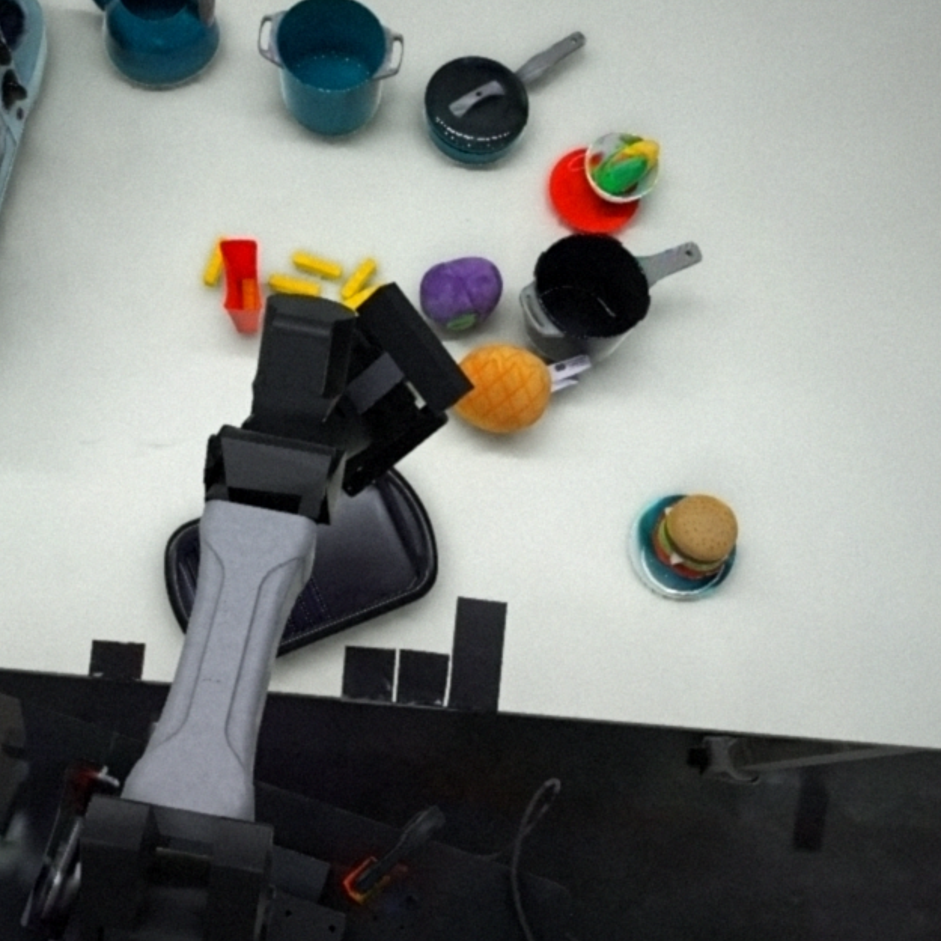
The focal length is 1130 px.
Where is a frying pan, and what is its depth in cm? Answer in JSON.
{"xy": [544, 56], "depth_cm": 122.2}
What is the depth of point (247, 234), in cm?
117.4
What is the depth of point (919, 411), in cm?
119.7
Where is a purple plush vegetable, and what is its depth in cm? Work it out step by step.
Location: (462, 283)
Edge pixels: (420, 292), (500, 292)
Apparent size = 500 - 420 = 80 px
Real size ≈ 8.1 cm
Depth = focal length × real size / apparent size = 1130 × 8.1 / 80 = 114.4 cm
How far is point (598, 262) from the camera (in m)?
1.155
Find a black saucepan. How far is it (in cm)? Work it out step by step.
Location: (589, 306)
Edge pixels: (558, 240), (642, 320)
Apparent size = √((642 - 558)² + (320 - 240)²) = 116 px
Real size ≈ 11.5 cm
Depth = focal length × real size / apparent size = 1130 × 11.5 / 116 = 112.0 cm
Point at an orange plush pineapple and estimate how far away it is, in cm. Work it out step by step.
Location: (509, 368)
Edge pixels: (515, 430), (526, 351)
Apparent size = √((526 - 515)² + (430 - 351)²) = 80 px
Real size ≈ 7.7 cm
Depth = focal length × real size / apparent size = 1130 × 7.7 / 80 = 108.8 cm
